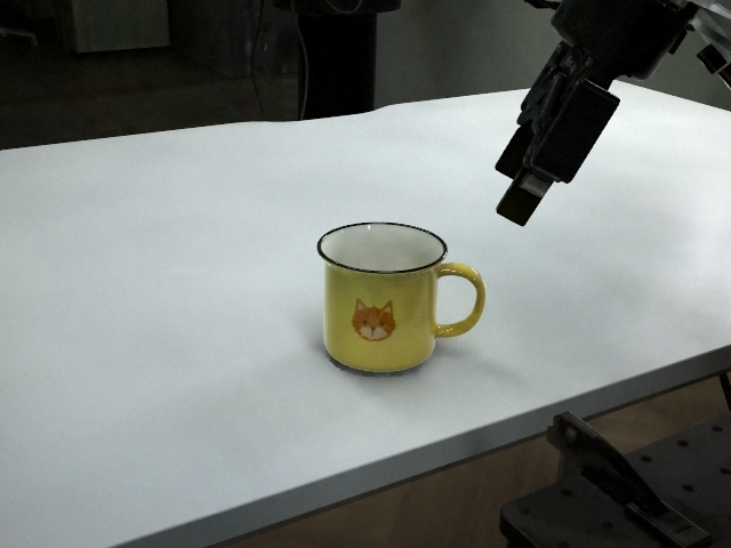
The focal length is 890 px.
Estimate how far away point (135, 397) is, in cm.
62.0
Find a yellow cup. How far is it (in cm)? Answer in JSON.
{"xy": [369, 288], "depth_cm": 62.2}
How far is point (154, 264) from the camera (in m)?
0.829
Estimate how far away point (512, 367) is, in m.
0.670
